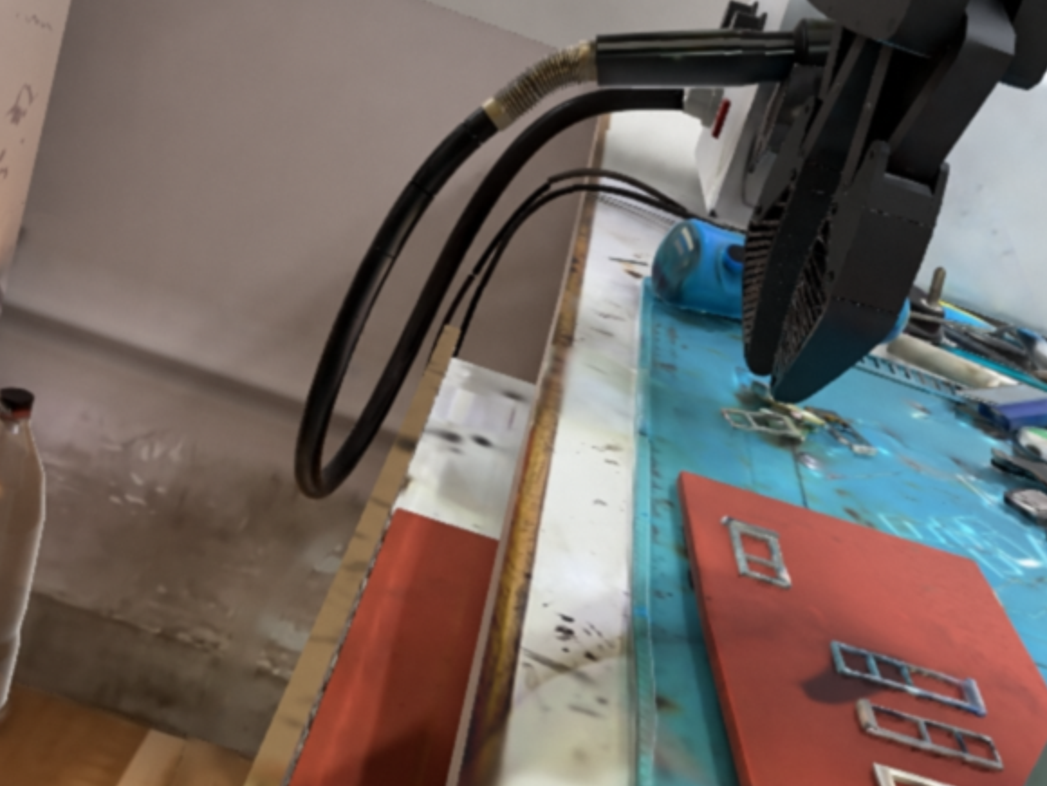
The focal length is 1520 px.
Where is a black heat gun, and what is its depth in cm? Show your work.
Position in the image: (697, 55)
Endpoints: (705, 28), (711, 88)
Apparent span = √((711 - 705)² + (88 - 28)²) = 60 px
Physical span ≈ 2.9 cm
Depth = focal length × physical span / apparent span = 1520 × 2.9 / 60 = 73.5 cm
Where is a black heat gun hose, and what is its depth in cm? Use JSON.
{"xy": [398, 221], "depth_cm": 76.7}
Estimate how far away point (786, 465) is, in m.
0.53
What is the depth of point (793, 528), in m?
0.46
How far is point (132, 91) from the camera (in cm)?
131.7
